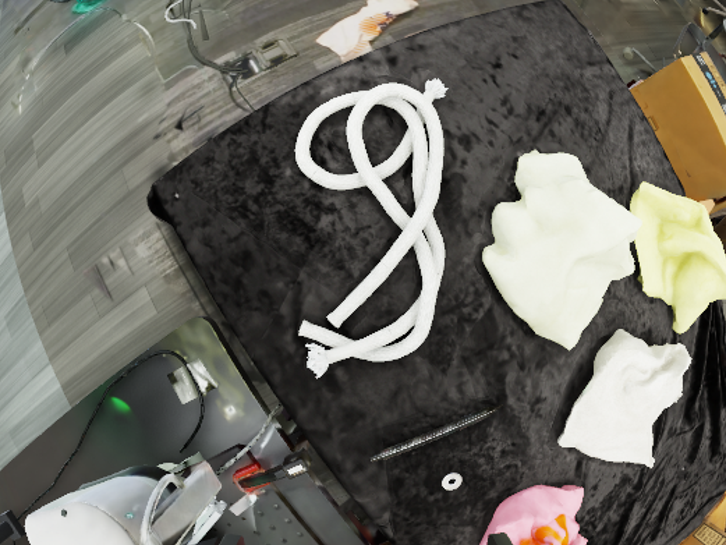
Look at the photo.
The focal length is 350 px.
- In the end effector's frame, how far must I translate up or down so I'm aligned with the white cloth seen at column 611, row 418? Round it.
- 3 cm down.
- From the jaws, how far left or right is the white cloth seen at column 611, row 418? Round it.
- 27 cm to the right.
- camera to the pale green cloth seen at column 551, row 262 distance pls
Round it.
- 27 cm.
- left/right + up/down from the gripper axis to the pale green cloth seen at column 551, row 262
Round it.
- 16 cm to the right, 13 cm up.
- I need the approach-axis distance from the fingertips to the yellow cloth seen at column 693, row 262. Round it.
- 16 cm.
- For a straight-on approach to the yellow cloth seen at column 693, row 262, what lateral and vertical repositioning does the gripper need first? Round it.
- 39 cm to the right, 14 cm up.
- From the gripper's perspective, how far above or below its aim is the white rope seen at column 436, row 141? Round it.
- 24 cm up.
